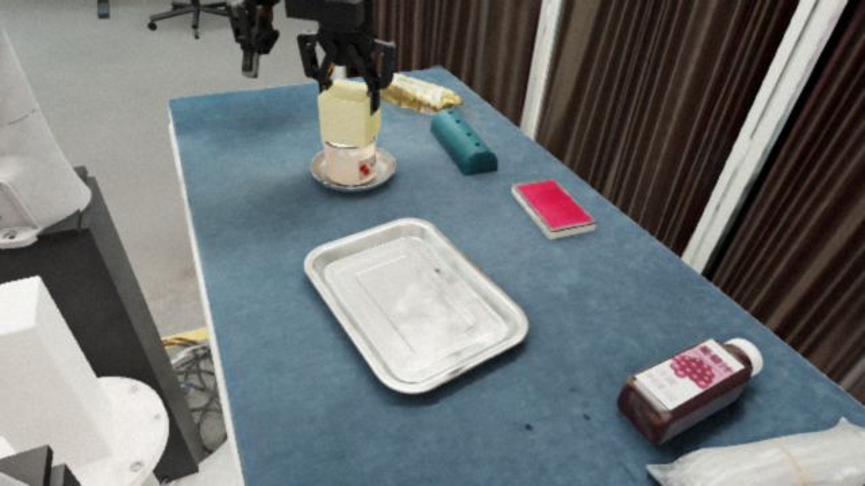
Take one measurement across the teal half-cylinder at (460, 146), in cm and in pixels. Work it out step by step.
Real size ≈ 5.8 cm
Opposite edges: (450, 156), (476, 133)
Size in the image = √((476 - 450)² + (156 - 133)²) = 35 px
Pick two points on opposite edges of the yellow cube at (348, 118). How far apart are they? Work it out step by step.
Real size ≈ 9.6 cm
Opposite edges: (344, 144), (354, 81)
Size in the image = √((354 - 344)² + (144 - 81)²) = 64 px
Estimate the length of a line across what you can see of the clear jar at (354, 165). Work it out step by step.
Real size ≈ 7.5 cm
Opposite edges: (325, 166), (375, 165)
Size in the image = √((375 - 325)² + (166 - 165)²) = 50 px
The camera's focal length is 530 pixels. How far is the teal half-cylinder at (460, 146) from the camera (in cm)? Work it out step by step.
Depth = focal length · real size / size in the image = 530 · 5.8 / 35 = 87.8 cm
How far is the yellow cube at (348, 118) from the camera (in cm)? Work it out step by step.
Depth = focal length · real size / size in the image = 530 · 9.6 / 64 = 79.5 cm
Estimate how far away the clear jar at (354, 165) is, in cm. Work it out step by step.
Depth = focal length · real size / size in the image = 530 · 7.5 / 50 = 79.5 cm
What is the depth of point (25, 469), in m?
0.44
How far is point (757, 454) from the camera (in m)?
0.46
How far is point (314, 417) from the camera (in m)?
0.50
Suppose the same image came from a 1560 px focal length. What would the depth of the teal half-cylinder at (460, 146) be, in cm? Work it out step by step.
Depth = focal length · real size / size in the image = 1560 · 5.8 / 35 = 258.5 cm
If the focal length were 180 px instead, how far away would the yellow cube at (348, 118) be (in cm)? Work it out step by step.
Depth = focal length · real size / size in the image = 180 · 9.6 / 64 = 27.0 cm
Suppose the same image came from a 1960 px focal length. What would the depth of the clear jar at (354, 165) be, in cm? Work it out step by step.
Depth = focal length · real size / size in the image = 1960 · 7.5 / 50 = 294.0 cm
